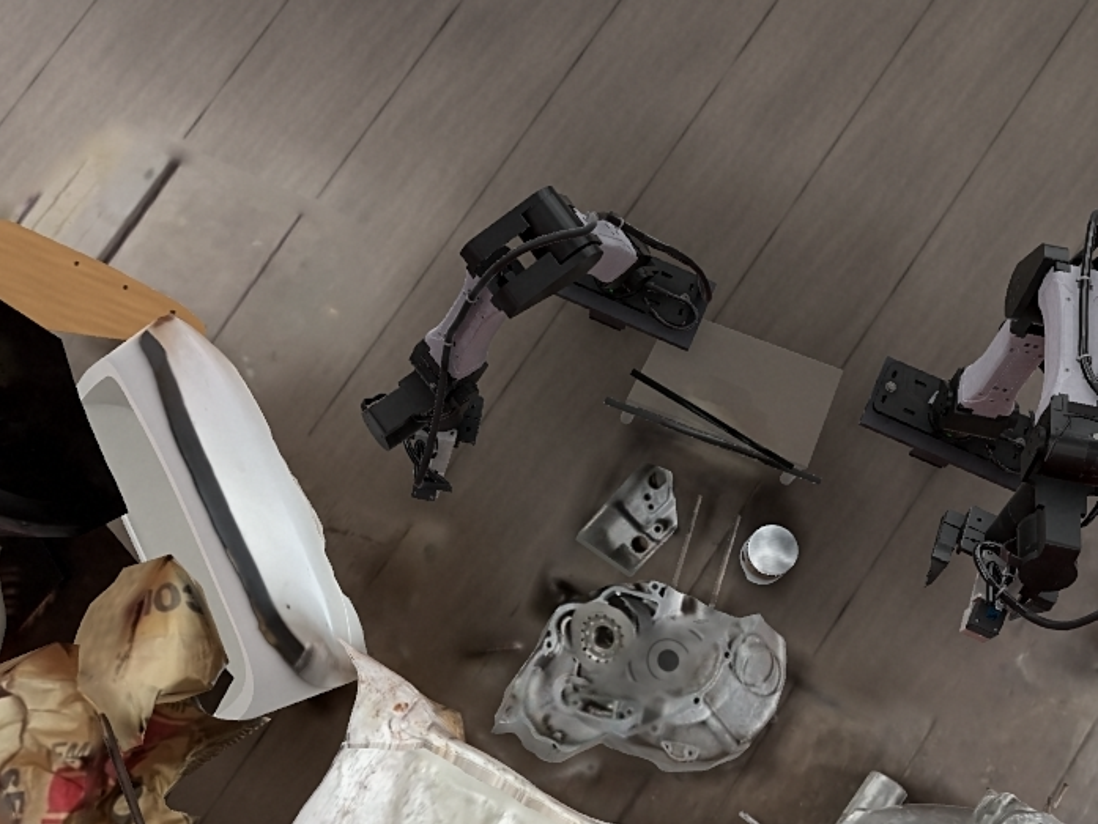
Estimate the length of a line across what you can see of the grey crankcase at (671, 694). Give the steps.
Physical span ≈ 27.1 cm
Edge pixels: (591, 592), (724, 762)
Span in the image = √((724 - 591)² + (762 - 592)²) = 216 px
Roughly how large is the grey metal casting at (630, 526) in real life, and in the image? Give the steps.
Physical span ≈ 13.6 cm
Edge pixels: (601, 559), (672, 481)
Span in the image = √((672 - 601)² + (559 - 481)²) = 105 px
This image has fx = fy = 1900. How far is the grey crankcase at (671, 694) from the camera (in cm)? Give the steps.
Distance from the camera = focal length × physical span / span in the image = 1900 × 27.1 / 216 = 238.4 cm
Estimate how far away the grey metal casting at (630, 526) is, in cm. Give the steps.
Distance from the camera = focal length × physical span / span in the image = 1900 × 13.6 / 105 = 246.1 cm
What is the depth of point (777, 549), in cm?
240.6
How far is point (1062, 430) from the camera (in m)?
1.839
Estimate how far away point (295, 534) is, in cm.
217.8
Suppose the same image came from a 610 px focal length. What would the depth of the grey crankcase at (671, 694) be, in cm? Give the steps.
Distance from the camera = focal length × physical span / span in the image = 610 × 27.1 / 216 = 76.5 cm
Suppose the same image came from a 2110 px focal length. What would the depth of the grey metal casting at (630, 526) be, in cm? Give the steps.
Distance from the camera = focal length × physical span / span in the image = 2110 × 13.6 / 105 = 273.3 cm
